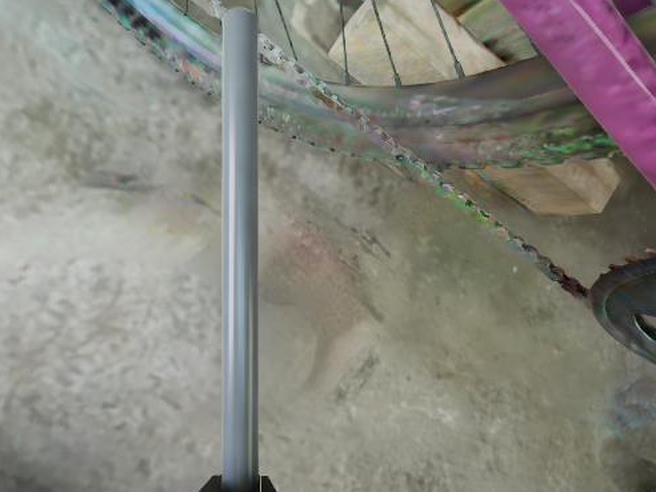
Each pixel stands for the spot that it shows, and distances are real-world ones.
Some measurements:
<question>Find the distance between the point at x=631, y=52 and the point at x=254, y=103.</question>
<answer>About 167mm.</answer>
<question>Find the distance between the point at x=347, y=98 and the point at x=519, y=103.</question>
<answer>About 122mm.</answer>
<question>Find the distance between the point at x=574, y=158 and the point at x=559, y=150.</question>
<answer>About 14mm.</answer>
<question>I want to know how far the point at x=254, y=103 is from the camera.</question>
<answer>About 58mm.</answer>
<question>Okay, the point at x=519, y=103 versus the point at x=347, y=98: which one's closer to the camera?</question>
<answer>The point at x=519, y=103.</answer>
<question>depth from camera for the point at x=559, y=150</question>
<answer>About 234mm.</answer>
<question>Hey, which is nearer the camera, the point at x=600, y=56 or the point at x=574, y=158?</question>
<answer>The point at x=600, y=56.</answer>
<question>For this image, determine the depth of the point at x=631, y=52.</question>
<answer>About 161mm.</answer>
